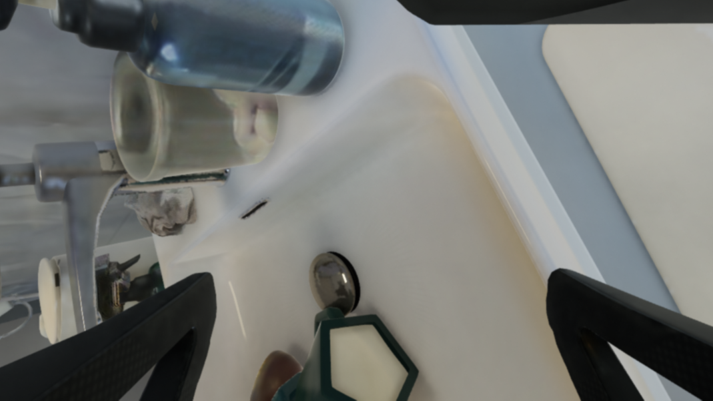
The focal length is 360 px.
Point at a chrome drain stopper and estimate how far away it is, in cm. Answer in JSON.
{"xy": [326, 278], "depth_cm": 37.0}
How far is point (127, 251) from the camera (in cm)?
60.1
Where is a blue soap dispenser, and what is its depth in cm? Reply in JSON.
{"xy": [231, 20], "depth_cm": 17.0}
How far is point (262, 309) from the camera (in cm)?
48.1
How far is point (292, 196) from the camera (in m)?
0.36
